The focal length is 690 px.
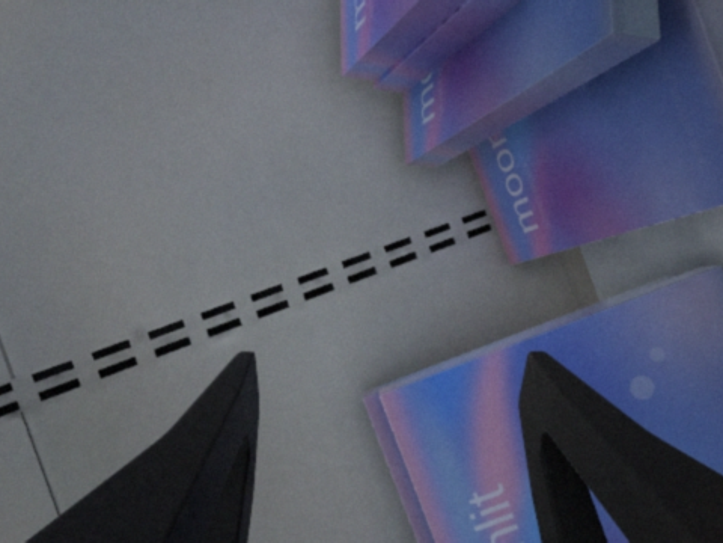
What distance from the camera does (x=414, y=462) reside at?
0.991ft

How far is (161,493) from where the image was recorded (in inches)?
3.11

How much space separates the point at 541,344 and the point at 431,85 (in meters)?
0.13

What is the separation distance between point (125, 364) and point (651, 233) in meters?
0.25

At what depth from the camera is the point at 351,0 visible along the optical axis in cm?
33.0

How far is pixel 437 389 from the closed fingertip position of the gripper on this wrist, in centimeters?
17.7

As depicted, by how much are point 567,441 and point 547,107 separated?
24.0cm

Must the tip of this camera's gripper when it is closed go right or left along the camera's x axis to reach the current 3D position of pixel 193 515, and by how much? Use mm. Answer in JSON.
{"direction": "left", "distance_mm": 25}

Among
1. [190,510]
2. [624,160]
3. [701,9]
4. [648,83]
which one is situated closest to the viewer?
[190,510]

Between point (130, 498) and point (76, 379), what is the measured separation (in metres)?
0.24

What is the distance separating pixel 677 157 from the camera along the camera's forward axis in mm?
265

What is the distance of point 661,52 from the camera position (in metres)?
0.26

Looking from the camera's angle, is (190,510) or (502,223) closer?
(190,510)

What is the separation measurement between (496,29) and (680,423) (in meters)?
0.18

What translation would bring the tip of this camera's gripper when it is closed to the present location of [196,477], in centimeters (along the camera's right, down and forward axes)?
(-2.5, 0.5, -4.8)

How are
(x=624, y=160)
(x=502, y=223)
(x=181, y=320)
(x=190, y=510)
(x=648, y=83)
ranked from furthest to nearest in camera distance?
(x=502, y=223), (x=181, y=320), (x=624, y=160), (x=648, y=83), (x=190, y=510)

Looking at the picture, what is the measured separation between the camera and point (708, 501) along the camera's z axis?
79mm

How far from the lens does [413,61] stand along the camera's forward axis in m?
0.32

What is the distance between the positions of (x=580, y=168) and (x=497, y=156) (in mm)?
59

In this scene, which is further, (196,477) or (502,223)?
(502,223)

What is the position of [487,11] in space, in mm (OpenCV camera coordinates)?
(49, -100, 270)

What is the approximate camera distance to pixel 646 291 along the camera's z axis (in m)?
0.31

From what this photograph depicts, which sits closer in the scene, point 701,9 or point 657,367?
point 701,9

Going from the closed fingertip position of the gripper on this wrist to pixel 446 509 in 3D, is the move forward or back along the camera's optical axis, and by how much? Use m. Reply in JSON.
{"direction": "forward", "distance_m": 0.170}

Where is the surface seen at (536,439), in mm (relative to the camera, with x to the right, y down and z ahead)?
(31, 29, 122)

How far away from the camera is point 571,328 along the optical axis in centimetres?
30.2

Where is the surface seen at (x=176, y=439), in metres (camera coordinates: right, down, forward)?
(-0.025, 0.022, 0.092)
